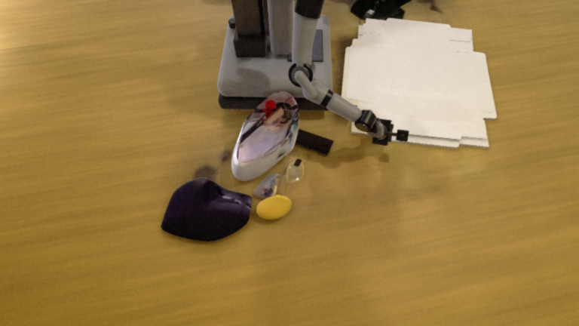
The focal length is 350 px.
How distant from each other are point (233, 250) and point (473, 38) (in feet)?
5.237

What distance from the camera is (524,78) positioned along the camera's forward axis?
1.680m

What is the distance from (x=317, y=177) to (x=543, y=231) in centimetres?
85.0

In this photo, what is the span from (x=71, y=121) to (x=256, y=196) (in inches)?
36.58

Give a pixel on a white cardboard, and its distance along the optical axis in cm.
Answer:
(439,74), 168.2 cm

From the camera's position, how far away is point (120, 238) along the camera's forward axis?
1302 millimetres

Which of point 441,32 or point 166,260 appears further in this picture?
point 441,32

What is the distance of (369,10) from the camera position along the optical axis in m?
1.900

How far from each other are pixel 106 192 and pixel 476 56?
1788mm

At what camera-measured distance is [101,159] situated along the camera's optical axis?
147.7cm

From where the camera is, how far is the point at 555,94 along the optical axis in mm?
1628

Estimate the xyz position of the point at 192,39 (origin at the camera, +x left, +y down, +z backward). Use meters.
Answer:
(0.505, -0.643, -1.850)

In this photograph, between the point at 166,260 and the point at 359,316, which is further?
the point at 166,260

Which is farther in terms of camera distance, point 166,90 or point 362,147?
point 166,90

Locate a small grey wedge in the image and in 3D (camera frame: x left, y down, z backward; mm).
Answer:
(266,189), at (88, 103, -1359)

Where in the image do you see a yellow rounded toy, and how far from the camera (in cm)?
[266,208], 129.0 cm

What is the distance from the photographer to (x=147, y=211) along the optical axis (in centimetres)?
135.4

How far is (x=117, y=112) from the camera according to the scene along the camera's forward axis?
5.273 feet

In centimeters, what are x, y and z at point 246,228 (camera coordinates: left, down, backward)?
(16.1, 24.2, -131.5)

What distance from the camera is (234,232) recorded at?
1.284 meters

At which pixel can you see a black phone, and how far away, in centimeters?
[324,146], 148.6 centimeters
